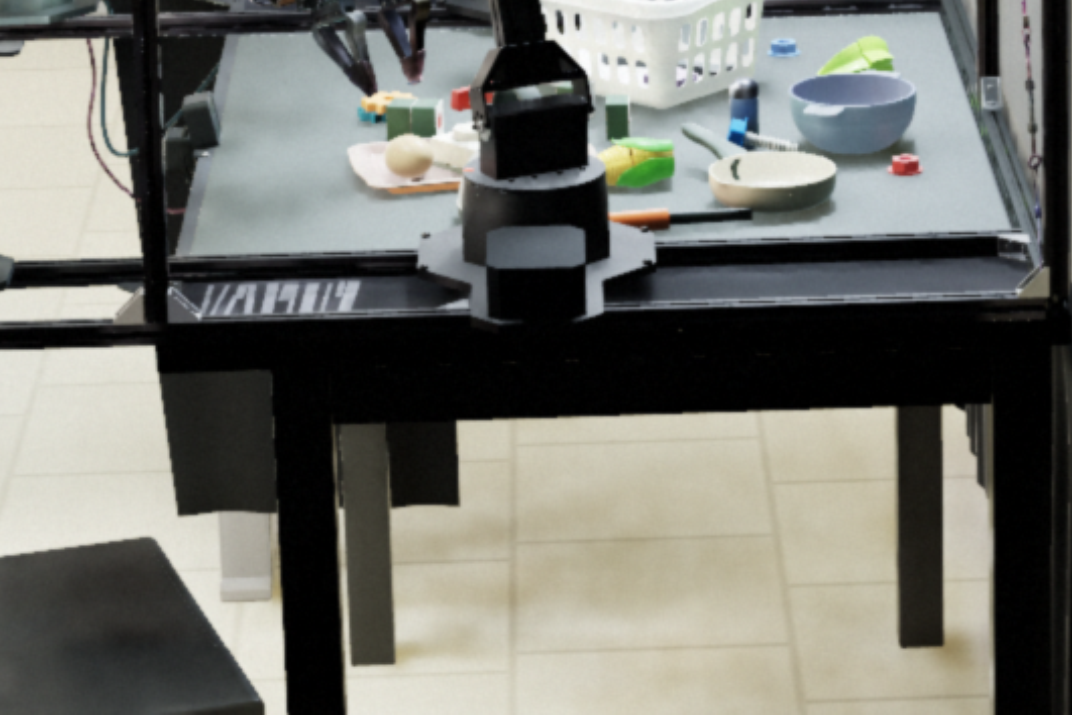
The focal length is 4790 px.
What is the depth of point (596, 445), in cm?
599.8
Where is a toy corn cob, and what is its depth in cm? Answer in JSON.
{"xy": [659, 162], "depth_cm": 439.6}
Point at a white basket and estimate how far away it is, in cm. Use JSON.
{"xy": [647, 45], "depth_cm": 463.0}
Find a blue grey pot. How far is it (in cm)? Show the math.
Location: (871, 104)
Endpoints: (791, 112), (914, 112)
Apparent span = 914 - 791 = 123 px
True span: about 11.4 cm
Distance = focal length * true span / apparent span = 4790 * 11.4 / 123 = 444.0 cm
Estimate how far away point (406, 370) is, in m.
4.052
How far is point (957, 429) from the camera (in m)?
6.024
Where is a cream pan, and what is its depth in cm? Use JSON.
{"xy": [770, 182], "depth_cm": 439.9}
